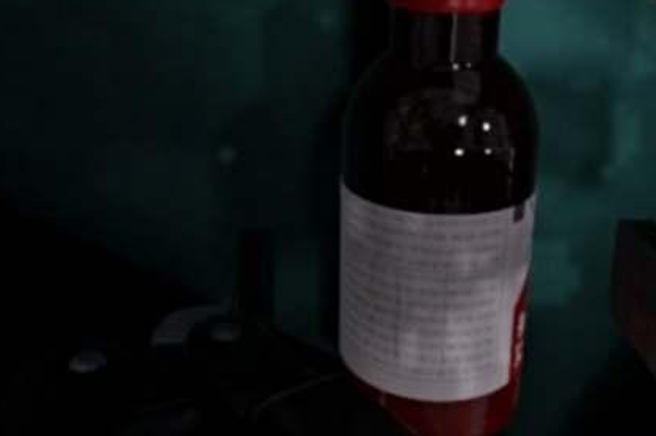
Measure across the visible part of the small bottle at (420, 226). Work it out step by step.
Physical size ~ 4.2 cm
Edge pixels: (340, 224), (531, 230)
Apparent size = sqrt((531 - 340)**2 + (230 - 224)**2) = 191 px
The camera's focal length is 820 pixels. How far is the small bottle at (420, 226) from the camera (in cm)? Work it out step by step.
Distance from the camera = focal length * physical size / apparent size = 820 * 4.2 / 191 = 18.0 cm
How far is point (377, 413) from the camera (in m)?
0.092
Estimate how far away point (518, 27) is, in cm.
20.0
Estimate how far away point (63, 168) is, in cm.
20.5
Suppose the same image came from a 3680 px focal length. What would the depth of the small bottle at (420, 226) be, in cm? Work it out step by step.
Distance from the camera = focal length * physical size / apparent size = 3680 * 4.2 / 191 = 80.9 cm
